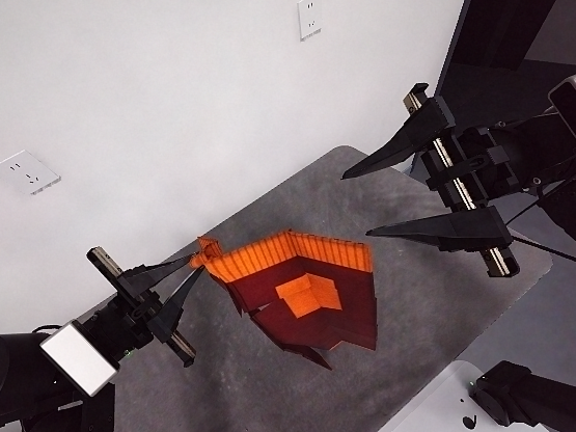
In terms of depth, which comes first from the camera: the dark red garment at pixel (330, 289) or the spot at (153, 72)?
dark red garment at pixel (330, 289)
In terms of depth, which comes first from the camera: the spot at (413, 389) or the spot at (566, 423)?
spot at (566, 423)
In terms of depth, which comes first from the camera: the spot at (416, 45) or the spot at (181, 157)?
spot at (181, 157)
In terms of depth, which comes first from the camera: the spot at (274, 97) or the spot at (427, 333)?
spot at (427, 333)
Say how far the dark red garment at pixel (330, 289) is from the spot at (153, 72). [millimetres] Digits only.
639
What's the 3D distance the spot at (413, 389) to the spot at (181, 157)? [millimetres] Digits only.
861
